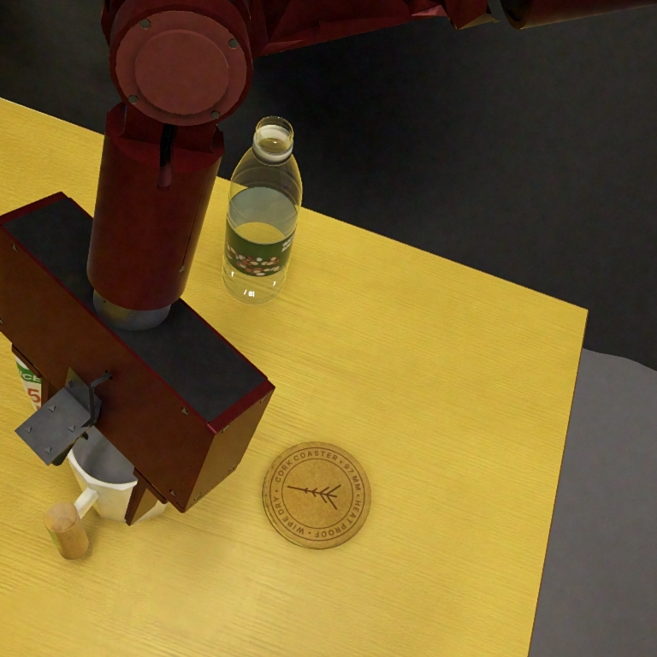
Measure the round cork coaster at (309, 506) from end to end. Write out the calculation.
Actual span ≈ 9.8 cm
Opposite edges: (278, 456), (355, 534)
Span in pixels = √((355 − 278)² + (534 − 456)²) = 110 px
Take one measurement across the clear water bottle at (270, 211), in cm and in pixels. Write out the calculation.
Actual span ≈ 6.1 cm
Opposite edges: (227, 205), (298, 215)
Span in pixels = √((298 − 227)² + (215 − 205)²) = 72 px
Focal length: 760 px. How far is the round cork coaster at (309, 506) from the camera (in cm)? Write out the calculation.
Distance = focal length × actual span ÷ span in pixels = 760 × 9.8 ÷ 110 = 67.7 cm
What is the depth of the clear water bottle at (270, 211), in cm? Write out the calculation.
Distance = focal length × actual span ÷ span in pixels = 760 × 6.1 ÷ 72 = 64.4 cm
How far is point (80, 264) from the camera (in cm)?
38.3
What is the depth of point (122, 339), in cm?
36.2
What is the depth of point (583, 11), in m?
0.30
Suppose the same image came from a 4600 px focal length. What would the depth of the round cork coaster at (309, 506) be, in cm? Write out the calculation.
Distance = focal length × actual span ÷ span in pixels = 4600 × 9.8 ÷ 110 = 409.8 cm
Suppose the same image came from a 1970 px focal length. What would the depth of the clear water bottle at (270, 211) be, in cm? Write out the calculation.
Distance = focal length × actual span ÷ span in pixels = 1970 × 6.1 ÷ 72 = 166.9 cm
